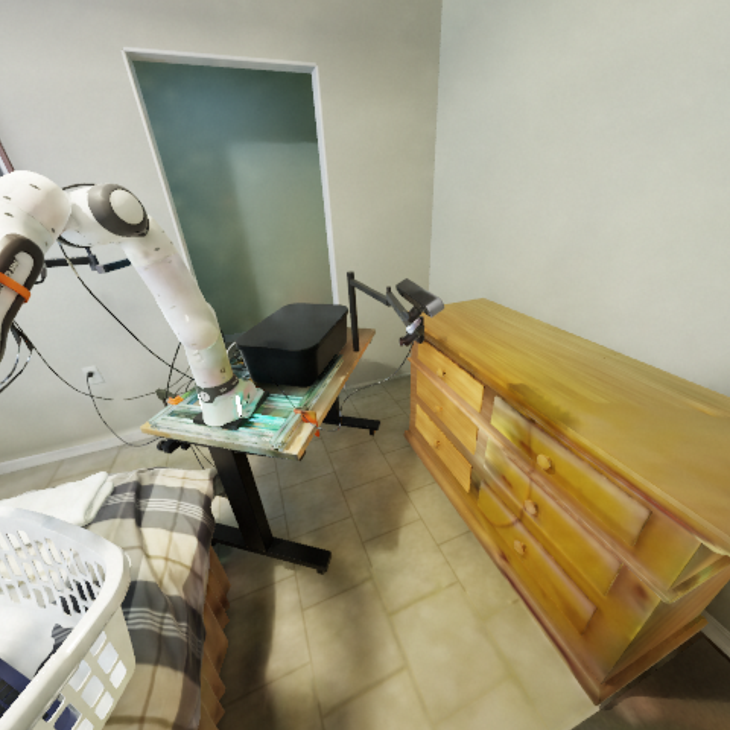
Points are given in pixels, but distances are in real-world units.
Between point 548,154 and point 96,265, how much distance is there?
1.671 m

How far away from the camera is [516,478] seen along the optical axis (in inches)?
43.84

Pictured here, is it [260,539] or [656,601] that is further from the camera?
[260,539]

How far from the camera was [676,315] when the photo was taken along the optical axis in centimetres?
100.3

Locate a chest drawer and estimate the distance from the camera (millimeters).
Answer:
[604, 569], 851 millimeters

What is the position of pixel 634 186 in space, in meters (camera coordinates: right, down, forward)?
(0.904, -0.600, 1.029)

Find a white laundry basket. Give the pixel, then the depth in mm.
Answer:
[108, 662], 611 mm

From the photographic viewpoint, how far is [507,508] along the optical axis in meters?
1.204

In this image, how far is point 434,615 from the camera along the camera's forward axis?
1.228 meters

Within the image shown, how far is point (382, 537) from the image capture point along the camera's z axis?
4.938ft

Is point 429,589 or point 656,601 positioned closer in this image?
point 656,601

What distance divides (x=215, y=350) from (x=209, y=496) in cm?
50.0

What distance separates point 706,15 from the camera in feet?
2.608

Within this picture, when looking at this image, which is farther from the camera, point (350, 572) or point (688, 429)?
point (350, 572)

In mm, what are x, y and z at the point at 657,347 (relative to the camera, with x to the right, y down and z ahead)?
(1009, -63, 1071)

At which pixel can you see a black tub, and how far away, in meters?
(314,333), 1.315 meters

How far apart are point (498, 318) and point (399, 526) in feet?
3.632

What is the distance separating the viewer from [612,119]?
3.436 feet

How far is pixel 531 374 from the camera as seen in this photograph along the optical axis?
3.485 feet

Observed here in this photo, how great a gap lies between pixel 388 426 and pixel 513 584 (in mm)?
1119
